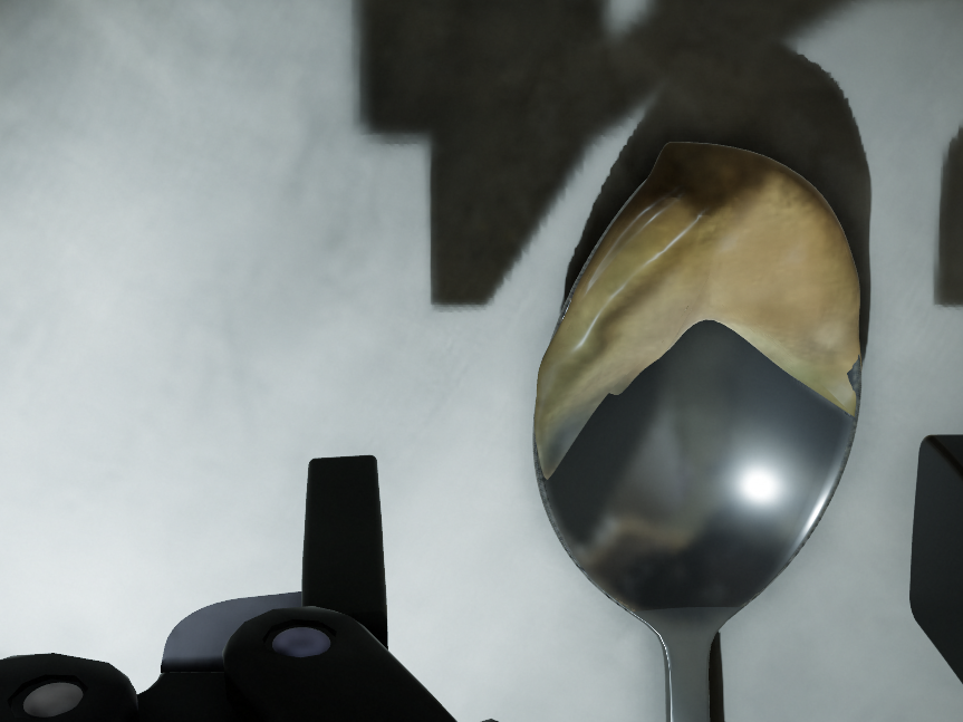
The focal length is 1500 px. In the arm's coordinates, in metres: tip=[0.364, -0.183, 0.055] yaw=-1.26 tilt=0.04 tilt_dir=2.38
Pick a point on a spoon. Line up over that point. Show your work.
Spoon: at (687, 494)
Where the gripper would land: (600, 418)
Error right in the image ≈ 0.012 m
Error up in the image ≈ -0.013 m
Image right, in the arm's axes = (cos(yaw), sin(yaw)) = (cos(-1.26), sin(-1.26)) = (0.306, -0.952)
Image up, in the arm's axes = (-sin(yaw), cos(yaw)) = (0.952, 0.306)
Move = error right * image right + error up * image up = 0.012 * (0.306, -0.952) + (-0.013) * (0.952, 0.306) = (-0.009, -0.015) m
Target = tip + move = (0.364, -0.183) + (-0.009, -0.015) = (0.355, -0.198) m
Length of the move = sqrt((-0.009)^2 + (-0.015)^2) = 0.017 m
Lined up before the move (within 0.02 m)? 0.017 < 0.02, so yes
